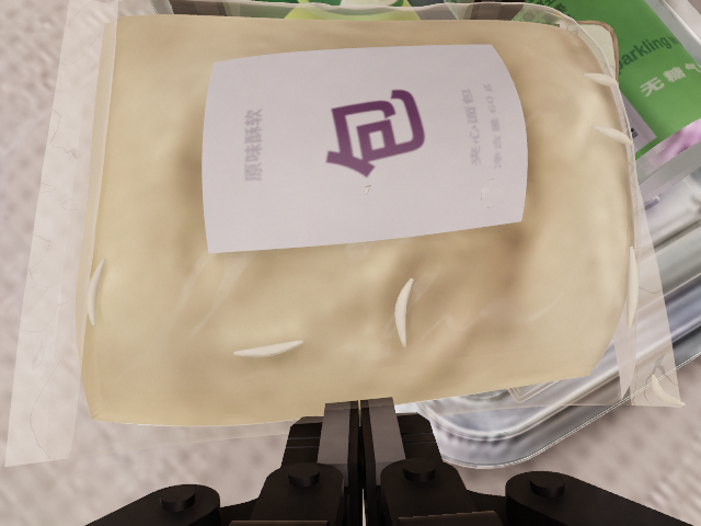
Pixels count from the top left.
1. is the point at x=627, y=29 nearer to camera compared to the plastic food bag at x=487, y=155
[A] No
[B] Yes
A
2. Tell me by how much the point at x=628, y=88 is farther from the camera than the point at x=434, y=455.
[A] 6.0 centimetres
[B] 10.7 centimetres
[C] 19.0 centimetres
[D] 34.0 centimetres
B
3. Estimate how far from the lens the point at x=516, y=180 is.
[A] 14.0 centimetres
[B] 29.2 centimetres
A
